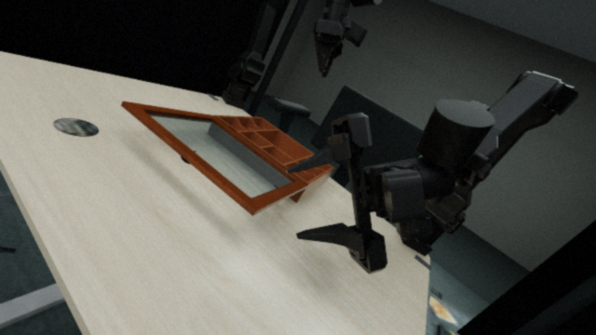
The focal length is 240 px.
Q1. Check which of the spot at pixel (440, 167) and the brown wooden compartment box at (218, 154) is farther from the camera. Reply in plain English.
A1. I think the brown wooden compartment box at (218, 154).

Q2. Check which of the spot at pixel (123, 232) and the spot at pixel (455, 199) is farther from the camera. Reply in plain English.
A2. I think the spot at pixel (455, 199).

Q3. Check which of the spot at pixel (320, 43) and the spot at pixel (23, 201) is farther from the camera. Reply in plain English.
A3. I think the spot at pixel (320, 43).

